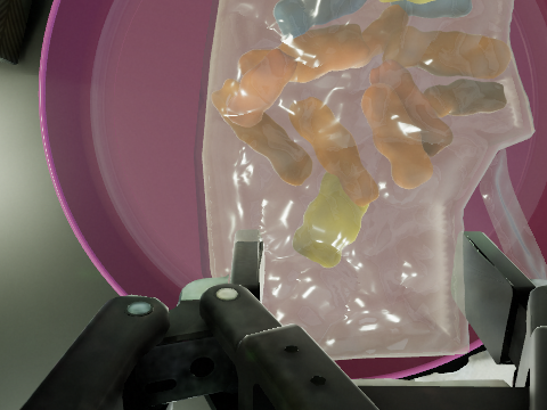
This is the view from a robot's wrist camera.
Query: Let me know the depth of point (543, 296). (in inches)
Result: 4.9
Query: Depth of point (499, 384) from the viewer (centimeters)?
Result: 10.1
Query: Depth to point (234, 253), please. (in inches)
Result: 5.9
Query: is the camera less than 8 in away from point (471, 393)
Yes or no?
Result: yes
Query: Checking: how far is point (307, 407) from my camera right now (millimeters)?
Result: 82
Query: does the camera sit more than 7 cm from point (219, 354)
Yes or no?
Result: yes
